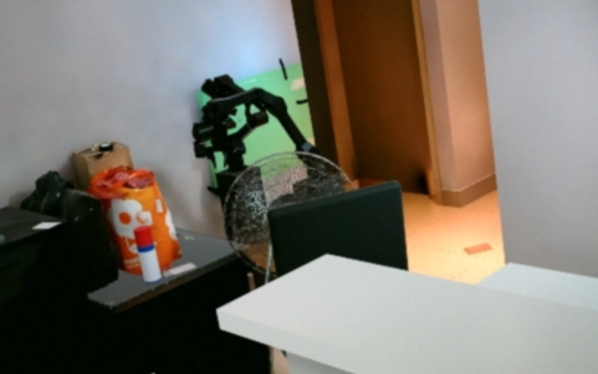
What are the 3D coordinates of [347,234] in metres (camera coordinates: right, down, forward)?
(0.153, 0.149, 2.862)

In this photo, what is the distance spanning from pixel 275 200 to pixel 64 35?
111.5 cm

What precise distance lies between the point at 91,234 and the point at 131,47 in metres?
0.918

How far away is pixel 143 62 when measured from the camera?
12.439ft

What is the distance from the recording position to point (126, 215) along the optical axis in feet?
10.743

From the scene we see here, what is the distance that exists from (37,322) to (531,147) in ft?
6.155

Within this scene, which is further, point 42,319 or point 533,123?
point 533,123

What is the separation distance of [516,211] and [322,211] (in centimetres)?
105.2

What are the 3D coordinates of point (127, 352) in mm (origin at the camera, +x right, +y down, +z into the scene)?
(-594, 573, 3142)

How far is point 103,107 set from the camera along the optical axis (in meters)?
3.683

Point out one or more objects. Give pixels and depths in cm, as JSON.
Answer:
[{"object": "wire fan", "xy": [251, 204], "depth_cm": 314.3}]

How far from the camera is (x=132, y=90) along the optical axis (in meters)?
3.767

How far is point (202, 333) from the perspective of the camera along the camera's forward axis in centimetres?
335.2

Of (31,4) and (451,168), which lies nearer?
(31,4)

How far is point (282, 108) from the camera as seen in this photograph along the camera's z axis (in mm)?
3411

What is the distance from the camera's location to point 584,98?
3157mm

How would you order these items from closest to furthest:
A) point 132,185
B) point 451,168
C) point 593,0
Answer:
point 593,0 < point 132,185 < point 451,168

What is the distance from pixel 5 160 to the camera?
3.420 metres
